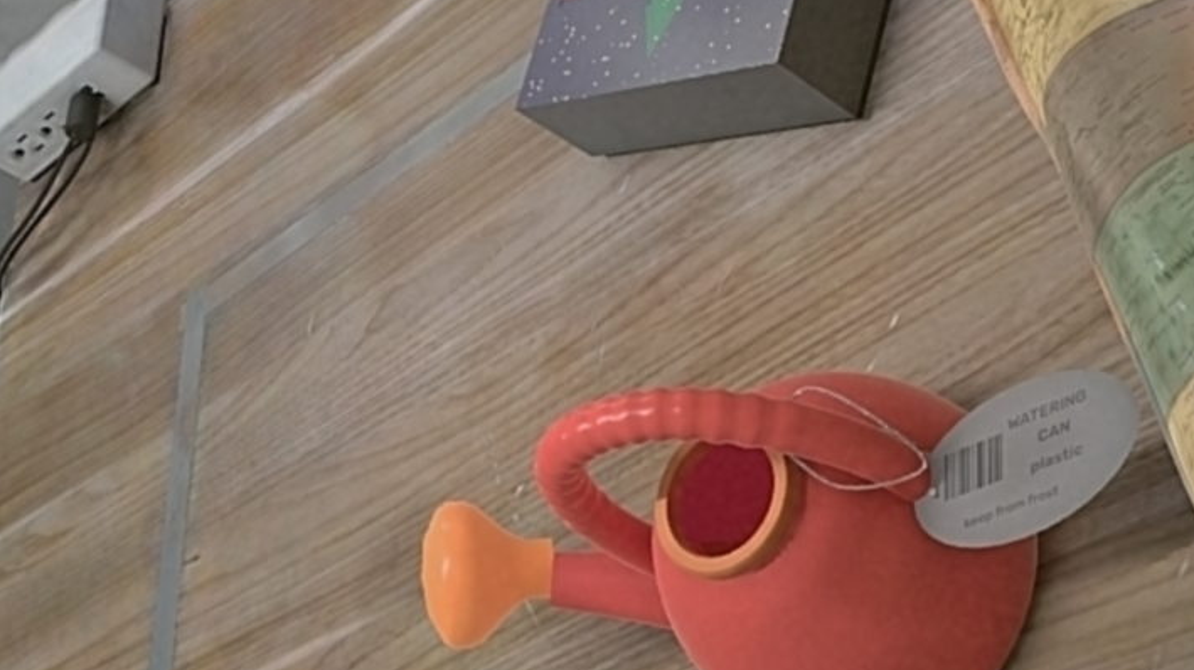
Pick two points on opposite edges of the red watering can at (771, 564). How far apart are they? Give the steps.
True span ≈ 20.5 cm
Endpoints: (423, 569), (1037, 561)
Apparent span = √((1037 - 423)² + (569 - 561)²) = 614 px
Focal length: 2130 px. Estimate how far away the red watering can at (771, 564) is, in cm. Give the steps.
Distance = focal length × true span / apparent span = 2130 × 20.5 / 614 = 71.1 cm
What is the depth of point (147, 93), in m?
1.315
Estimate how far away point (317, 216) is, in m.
1.102
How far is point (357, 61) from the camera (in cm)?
114.1
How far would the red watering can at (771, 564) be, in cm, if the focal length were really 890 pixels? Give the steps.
Distance = focal length × true span / apparent span = 890 × 20.5 / 614 = 29.7 cm
